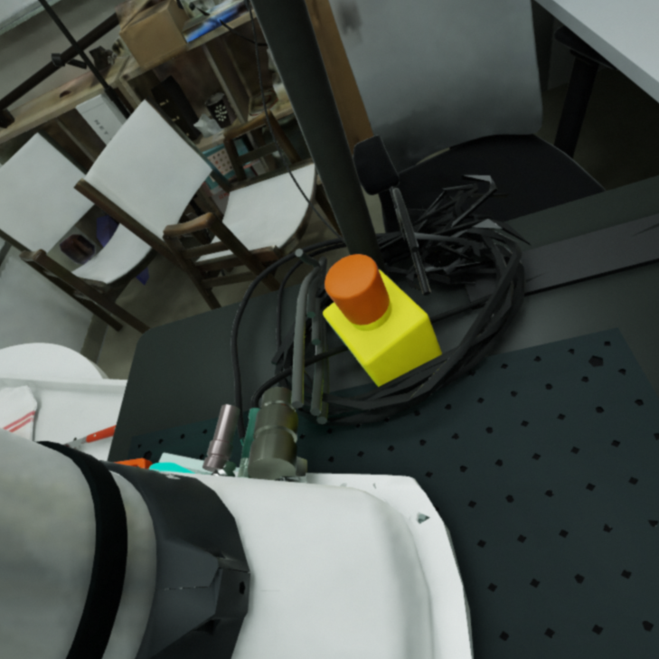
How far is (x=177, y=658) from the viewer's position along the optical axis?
0.13m

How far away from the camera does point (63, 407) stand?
75.8 cm

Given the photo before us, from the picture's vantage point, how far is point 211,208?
2.07 m

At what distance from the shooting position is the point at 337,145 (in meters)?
0.28

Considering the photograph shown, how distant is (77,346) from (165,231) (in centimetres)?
99.9

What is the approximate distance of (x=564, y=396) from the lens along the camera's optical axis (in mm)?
289

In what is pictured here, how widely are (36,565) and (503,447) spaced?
0.897 ft

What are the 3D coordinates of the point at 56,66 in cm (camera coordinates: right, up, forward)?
(-101.9, 97.6, 161.7)

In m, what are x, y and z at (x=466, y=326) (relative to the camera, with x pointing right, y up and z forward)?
(0.127, 0.001, 0.364)

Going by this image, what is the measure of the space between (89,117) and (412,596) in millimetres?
2047

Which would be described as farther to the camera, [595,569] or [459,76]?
[459,76]

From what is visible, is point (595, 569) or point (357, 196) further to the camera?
point (357, 196)

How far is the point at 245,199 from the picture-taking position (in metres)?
1.66

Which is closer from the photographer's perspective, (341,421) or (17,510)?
(17,510)

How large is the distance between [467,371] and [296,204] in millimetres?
1272

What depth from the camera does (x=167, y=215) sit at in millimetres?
1512

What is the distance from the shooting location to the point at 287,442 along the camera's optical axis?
23.7cm
